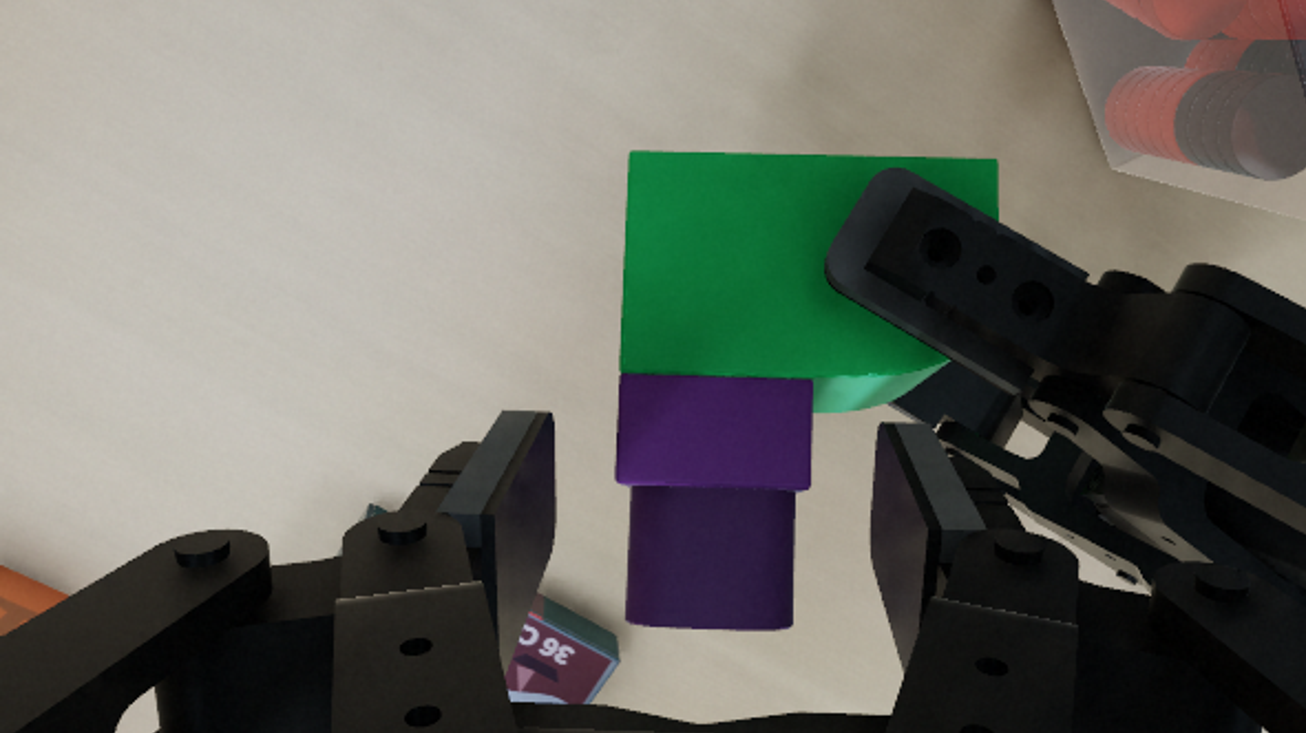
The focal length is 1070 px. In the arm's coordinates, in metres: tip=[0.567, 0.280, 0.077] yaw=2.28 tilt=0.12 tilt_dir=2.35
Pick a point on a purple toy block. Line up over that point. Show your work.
Purple toy block: pixel (692, 502)
Spot straight below the gripper: (698, 433)
Offset right in the picture: about -0.001 m
Offset up in the picture: about -0.011 m
Picture right, in the arm's axes = (cos(yaw), sin(yaw)) = (cos(2.28), sin(2.28)) = (-0.651, 0.759)
Picture up, in the arm's axes = (-sin(yaw), cos(yaw)) = (-0.759, -0.651)
Move = offset right * picture right + offset up * picture up = -0.001 * (-0.651, 0.759) + (-0.011) * (-0.759, -0.651) = (0.009, 0.006) m
Target = tip + move = (0.567, 0.280) + (0.009, 0.006) = (0.576, 0.286) m
Distance to move = sqrt(0.009^2 + 0.006^2) = 0.011 m
Lined up to begin with (within 0.02 m)? 0.011 < 0.02, so yes
